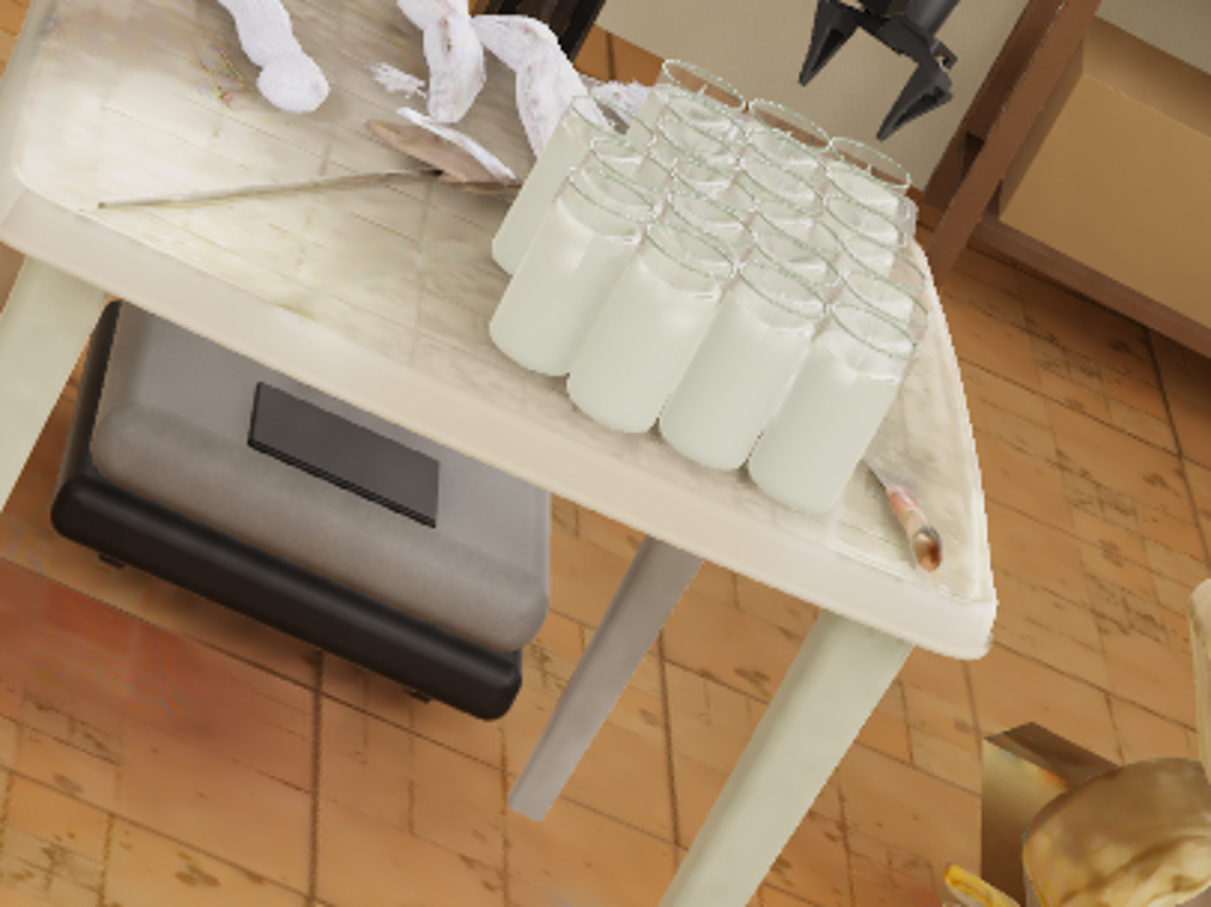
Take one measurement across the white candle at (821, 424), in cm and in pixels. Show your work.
True span ≈ 16.8 cm
Opposite edges: (778, 500), (884, 316)
Apparent span = √((884 − 778)² + (500 − 316)²) = 212 px
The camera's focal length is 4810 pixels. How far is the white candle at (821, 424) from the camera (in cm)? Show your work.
Depth = focal length × true span / apparent span = 4810 × 16.8 / 212 = 381.2 cm
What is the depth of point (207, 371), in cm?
471.3
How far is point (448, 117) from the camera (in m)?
4.147
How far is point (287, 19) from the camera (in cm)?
411.6
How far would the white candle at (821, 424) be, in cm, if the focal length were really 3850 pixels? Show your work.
Depth = focal length × true span / apparent span = 3850 × 16.8 / 212 = 305.1 cm
